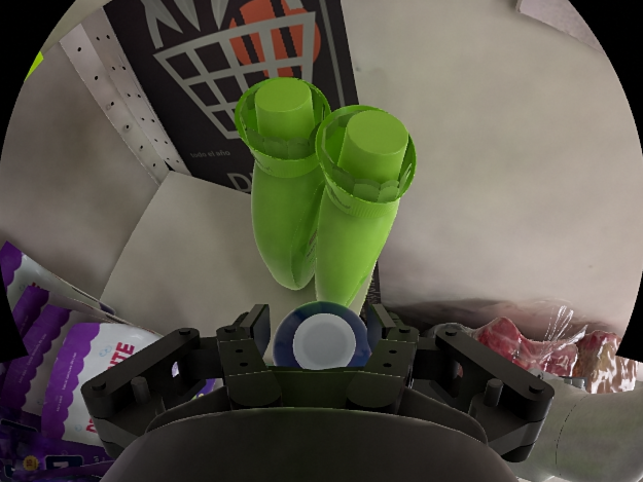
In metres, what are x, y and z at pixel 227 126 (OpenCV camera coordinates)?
(-0.133, -0.162, 0.385)

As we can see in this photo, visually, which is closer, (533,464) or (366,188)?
(366,188)

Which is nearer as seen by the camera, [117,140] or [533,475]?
[533,475]

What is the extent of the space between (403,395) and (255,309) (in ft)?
0.303

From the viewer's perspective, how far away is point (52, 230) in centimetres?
29.8

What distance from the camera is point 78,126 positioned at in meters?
0.289

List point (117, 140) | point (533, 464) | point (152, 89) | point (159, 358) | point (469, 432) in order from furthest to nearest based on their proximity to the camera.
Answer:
1. point (117, 140)
2. point (152, 89)
3. point (533, 464)
4. point (159, 358)
5. point (469, 432)

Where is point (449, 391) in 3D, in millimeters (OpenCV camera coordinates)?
(49, 58, 97)

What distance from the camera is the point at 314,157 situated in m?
0.200

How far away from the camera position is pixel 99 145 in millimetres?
339

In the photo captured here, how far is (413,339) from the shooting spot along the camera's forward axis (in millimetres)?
104

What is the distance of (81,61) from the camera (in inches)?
9.43

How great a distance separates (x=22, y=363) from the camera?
0.600 feet

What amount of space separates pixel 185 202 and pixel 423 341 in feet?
1.563

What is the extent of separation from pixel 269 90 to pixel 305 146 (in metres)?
0.044

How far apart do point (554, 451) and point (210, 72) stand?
59.3 centimetres

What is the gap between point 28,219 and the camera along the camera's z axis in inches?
9.87
